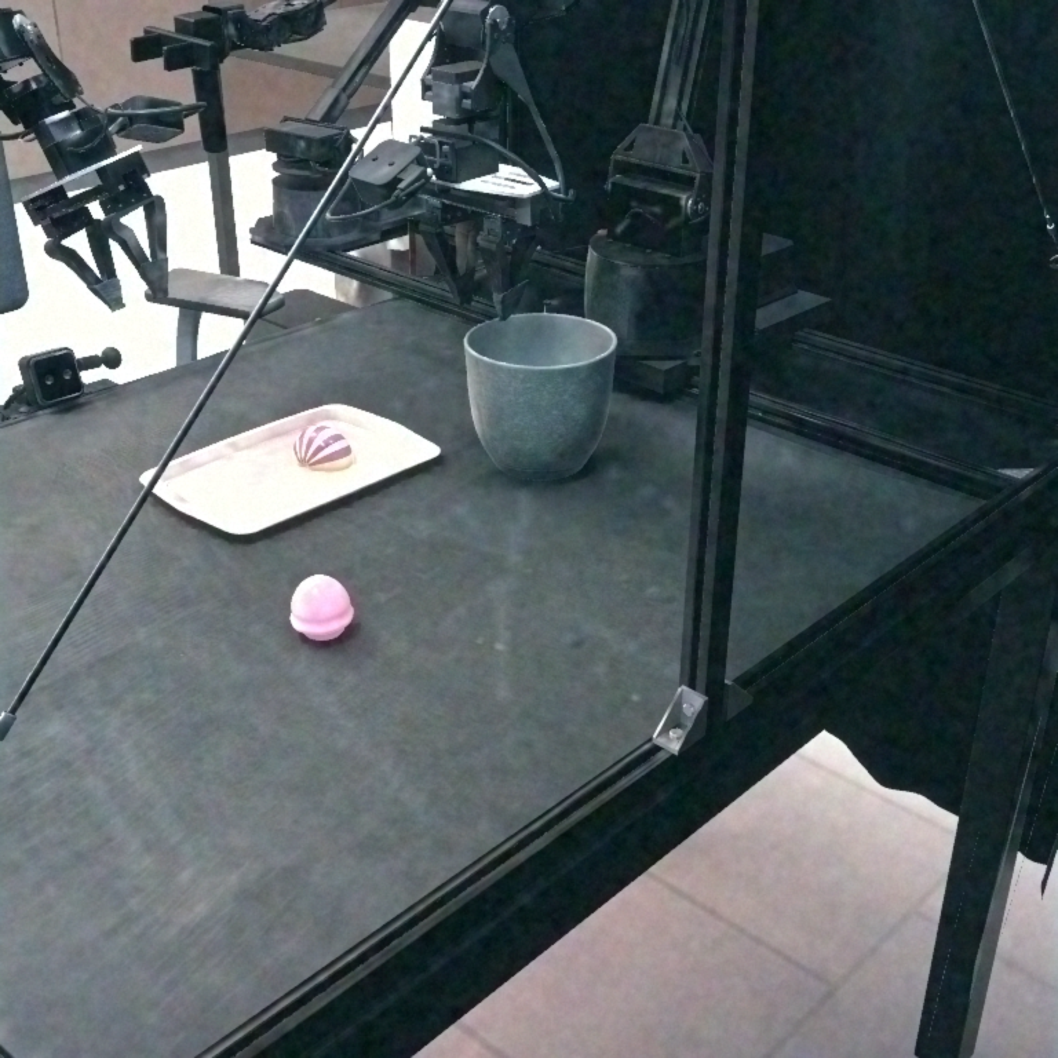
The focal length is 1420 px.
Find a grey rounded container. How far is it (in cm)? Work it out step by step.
Position in the image: (532, 401)
Edges: (470, 396), (610, 396)
Size in pixels = 610 - 470 = 140 px
True size ~ 11.4 cm
Distance from the camera = focal length * true size / size in pixels = 1420 * 11.4 / 140 = 115.6 cm
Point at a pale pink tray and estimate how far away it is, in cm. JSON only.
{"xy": [241, 499], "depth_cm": 114.2}
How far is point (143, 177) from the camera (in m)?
1.139
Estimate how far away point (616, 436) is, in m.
1.259
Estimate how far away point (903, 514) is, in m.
1.130
